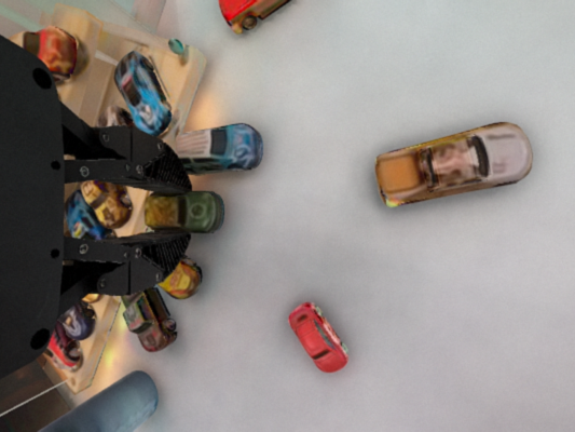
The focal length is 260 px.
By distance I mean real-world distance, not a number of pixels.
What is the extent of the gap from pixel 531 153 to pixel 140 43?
0.261m

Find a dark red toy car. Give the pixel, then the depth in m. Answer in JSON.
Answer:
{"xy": [147, 325], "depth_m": 0.192}

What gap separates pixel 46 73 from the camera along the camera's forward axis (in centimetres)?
6.3

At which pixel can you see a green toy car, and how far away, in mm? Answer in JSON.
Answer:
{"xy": [188, 212], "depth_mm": 177}

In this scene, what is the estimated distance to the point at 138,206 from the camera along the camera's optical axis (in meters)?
0.199

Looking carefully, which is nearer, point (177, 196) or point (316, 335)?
point (316, 335)

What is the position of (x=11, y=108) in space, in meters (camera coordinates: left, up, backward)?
(0.065, 0.025, -0.055)

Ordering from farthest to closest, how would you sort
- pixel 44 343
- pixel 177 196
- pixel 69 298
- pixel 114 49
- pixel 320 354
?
pixel 114 49 > pixel 177 196 > pixel 320 354 > pixel 69 298 > pixel 44 343

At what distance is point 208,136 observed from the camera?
165 mm

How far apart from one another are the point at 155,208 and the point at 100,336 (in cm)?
14.8

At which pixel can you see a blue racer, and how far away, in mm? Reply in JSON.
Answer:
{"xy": [134, 82], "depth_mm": 174}

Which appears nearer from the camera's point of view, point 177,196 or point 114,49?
point 177,196

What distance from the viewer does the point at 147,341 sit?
0.195m

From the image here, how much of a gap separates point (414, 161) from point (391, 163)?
0.034ft

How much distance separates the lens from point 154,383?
21.3 cm

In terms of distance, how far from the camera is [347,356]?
155mm

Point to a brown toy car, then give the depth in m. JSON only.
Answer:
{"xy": [442, 173], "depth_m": 0.123}

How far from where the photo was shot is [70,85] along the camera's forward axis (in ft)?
0.557

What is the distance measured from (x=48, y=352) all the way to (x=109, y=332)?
2.08 inches

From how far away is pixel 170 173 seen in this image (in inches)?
6.09

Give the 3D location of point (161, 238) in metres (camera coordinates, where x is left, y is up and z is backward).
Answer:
(0.075, -0.013, -0.145)
